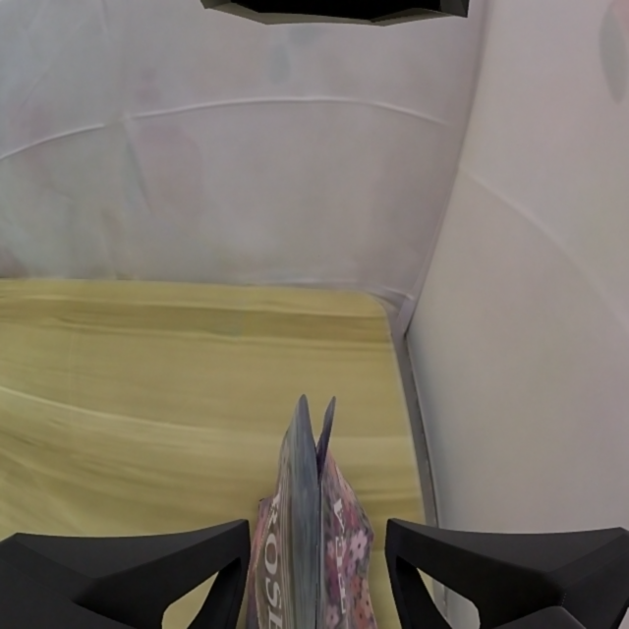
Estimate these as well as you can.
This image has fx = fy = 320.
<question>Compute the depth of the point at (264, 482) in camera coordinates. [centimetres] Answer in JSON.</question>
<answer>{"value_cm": 20.5}</answer>
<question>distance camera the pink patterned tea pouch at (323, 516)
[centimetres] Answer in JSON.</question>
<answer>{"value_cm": 9.6}</answer>
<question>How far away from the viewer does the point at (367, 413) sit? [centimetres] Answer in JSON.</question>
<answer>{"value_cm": 25.4}</answer>
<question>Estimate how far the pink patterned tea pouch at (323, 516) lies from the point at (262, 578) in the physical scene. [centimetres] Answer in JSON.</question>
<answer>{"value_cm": 4.8}</answer>
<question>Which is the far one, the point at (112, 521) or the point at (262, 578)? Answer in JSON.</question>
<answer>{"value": "point at (112, 521)"}</answer>
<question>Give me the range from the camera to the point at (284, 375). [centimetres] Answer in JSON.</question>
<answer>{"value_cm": 27.6}</answer>
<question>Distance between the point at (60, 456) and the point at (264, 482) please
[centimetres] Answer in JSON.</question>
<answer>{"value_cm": 17.5}</answer>
